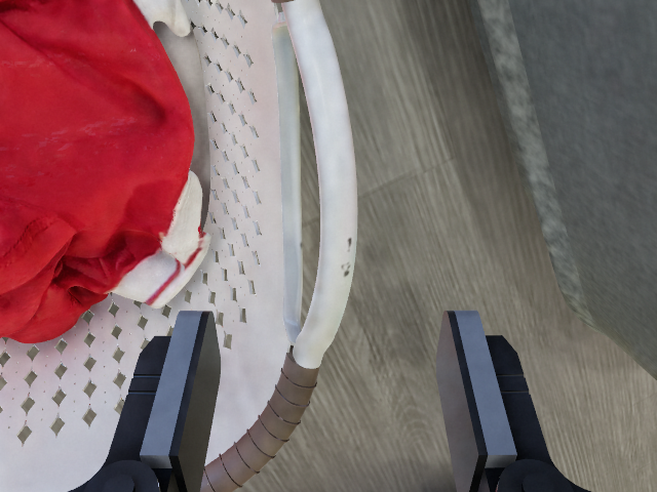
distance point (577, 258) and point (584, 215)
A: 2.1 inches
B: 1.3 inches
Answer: B
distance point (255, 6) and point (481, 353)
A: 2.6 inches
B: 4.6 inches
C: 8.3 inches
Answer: B
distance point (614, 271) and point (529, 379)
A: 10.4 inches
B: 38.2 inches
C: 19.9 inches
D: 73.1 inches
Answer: A
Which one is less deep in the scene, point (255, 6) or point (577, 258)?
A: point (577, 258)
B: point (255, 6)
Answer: B
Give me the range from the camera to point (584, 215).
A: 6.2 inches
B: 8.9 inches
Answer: B
